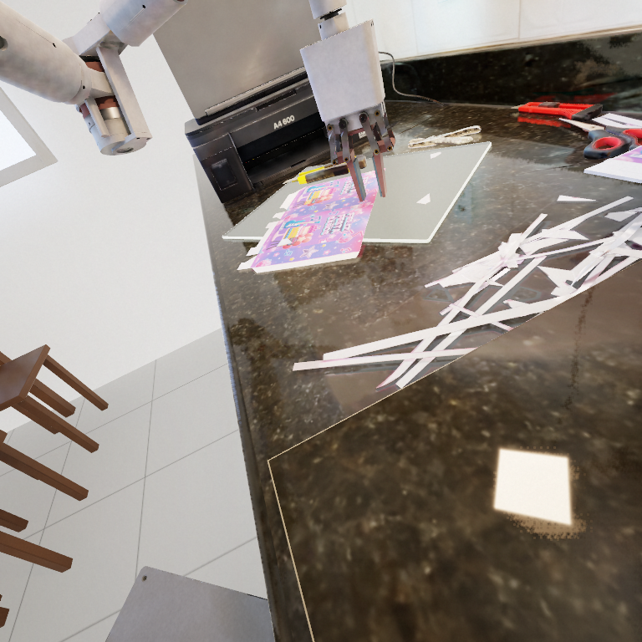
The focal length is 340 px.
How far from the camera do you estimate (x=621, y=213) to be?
347 mm

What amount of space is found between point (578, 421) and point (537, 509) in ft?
0.176

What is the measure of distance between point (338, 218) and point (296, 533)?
0.452 m

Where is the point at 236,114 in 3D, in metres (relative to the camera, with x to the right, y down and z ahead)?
(-0.176, -0.434, 0.716)

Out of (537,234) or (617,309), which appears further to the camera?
(537,234)

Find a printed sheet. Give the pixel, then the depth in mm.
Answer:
(317, 216), 571 mm

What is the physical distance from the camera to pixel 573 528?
0.485 ft

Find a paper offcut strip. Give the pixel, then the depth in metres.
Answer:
(515, 246), 0.351 metres

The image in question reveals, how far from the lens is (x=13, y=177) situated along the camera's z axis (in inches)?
54.57

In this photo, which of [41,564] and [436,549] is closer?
[436,549]

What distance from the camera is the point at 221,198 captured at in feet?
2.598

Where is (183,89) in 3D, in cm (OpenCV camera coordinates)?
(-28.4, -47.7, 70.4)

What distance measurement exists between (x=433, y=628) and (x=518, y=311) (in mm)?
234

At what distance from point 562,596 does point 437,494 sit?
5.7cm

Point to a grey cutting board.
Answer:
(411, 180)

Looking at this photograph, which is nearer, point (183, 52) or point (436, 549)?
point (436, 549)

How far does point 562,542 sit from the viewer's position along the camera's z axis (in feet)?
0.477

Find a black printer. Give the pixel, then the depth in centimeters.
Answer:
[262,135], 74.8 centimeters

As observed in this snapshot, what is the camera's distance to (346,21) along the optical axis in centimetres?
38.9

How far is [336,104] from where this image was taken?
0.436m

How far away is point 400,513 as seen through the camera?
0.173 metres
